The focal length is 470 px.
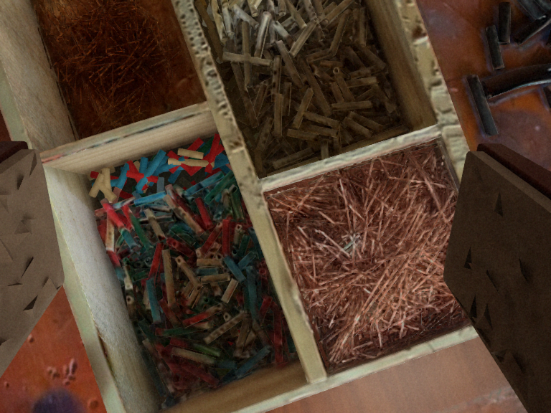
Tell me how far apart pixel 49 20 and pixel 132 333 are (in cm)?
13.5

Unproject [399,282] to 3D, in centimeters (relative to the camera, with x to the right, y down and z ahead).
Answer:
(4.1, 2.5, 15.6)

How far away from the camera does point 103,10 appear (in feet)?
0.664

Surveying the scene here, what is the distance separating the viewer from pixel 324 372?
0.155 m

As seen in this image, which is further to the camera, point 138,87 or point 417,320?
point 138,87

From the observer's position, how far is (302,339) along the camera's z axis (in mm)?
155

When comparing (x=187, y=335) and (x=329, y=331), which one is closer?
(x=329, y=331)

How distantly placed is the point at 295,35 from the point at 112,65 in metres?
0.077

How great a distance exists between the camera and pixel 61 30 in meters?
0.202

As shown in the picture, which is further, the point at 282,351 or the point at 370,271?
the point at 282,351

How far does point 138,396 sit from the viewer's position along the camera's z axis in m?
0.168

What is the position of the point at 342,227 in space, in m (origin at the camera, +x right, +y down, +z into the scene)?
(0.022, 0.007, 0.158)

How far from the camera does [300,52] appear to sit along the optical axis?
0.192 metres

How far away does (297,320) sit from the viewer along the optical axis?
0.155m

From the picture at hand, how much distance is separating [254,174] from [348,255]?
0.135 ft

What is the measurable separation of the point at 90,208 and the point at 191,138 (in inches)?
1.90

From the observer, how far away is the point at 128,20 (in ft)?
0.665

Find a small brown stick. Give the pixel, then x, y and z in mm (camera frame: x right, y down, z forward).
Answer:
(309,72), at (13, -50, 177)
